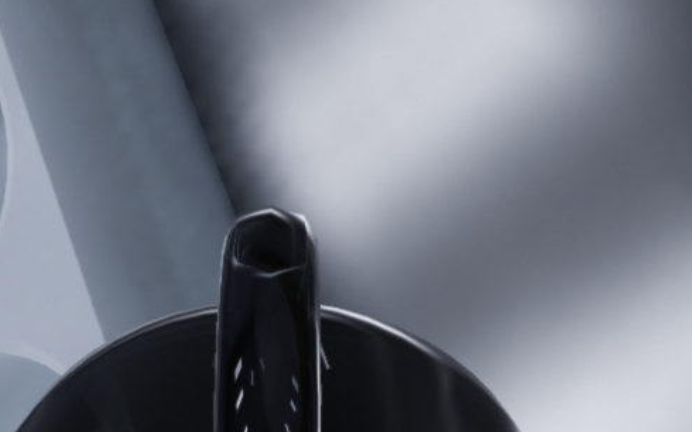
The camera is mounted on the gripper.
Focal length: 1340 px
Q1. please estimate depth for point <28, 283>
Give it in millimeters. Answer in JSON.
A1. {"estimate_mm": 215}

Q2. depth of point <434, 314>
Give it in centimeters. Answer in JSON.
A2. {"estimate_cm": 24.6}

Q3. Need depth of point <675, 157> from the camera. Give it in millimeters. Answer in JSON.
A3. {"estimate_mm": 229}

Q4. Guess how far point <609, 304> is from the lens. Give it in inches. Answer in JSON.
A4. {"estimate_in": 9.1}

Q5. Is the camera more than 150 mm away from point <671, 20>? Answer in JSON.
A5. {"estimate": true}

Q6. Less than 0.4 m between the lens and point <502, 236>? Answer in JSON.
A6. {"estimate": true}

